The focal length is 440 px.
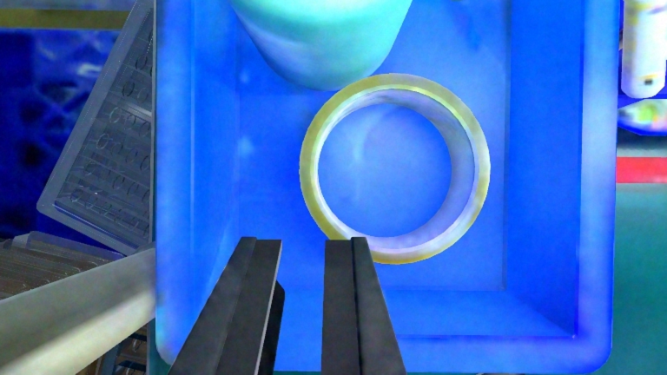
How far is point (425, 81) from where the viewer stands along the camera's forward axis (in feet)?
0.67

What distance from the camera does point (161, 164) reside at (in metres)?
0.18

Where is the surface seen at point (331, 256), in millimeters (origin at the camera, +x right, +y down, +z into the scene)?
(-1, 19, 121)

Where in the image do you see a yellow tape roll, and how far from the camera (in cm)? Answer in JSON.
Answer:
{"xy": [455, 213], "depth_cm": 21.4}

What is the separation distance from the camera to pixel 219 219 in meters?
0.21

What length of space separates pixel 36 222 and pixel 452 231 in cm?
90.7

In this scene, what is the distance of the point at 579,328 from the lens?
0.583 feet

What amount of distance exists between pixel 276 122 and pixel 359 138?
0.05 meters

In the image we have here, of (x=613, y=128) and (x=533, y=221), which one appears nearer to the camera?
(x=613, y=128)

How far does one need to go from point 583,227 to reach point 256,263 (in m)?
0.14

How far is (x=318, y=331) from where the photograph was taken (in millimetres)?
182

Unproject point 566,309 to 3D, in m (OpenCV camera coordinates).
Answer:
(0.099, 0.052, 0.185)

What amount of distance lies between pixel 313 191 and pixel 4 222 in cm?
90.7

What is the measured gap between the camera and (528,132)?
221mm

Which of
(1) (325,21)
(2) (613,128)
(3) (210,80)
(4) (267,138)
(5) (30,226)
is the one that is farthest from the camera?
(5) (30,226)

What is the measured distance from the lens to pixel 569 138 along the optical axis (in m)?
0.18

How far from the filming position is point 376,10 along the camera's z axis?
5.35 inches

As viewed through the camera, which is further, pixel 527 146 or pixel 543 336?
pixel 527 146
